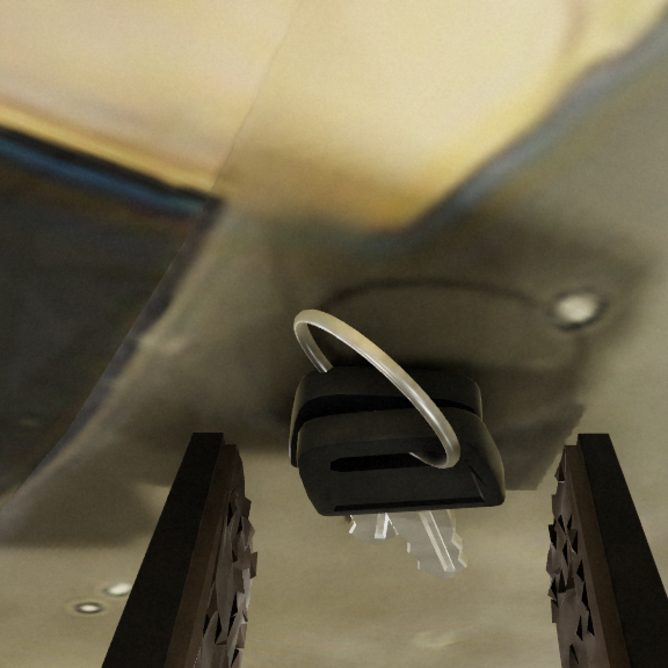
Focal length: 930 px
Is my end effector aligned on the spot at pixel (x=459, y=557) inside 1 cm? True or false?

false

What distance is the spot at pixel (x=367, y=532) from the robot's fingertips (cm)?

approximately 2.6 cm

Is the gap between the fingertips and the spot at pixel (x=441, y=556) smaller than 5 cm? True or false?

true

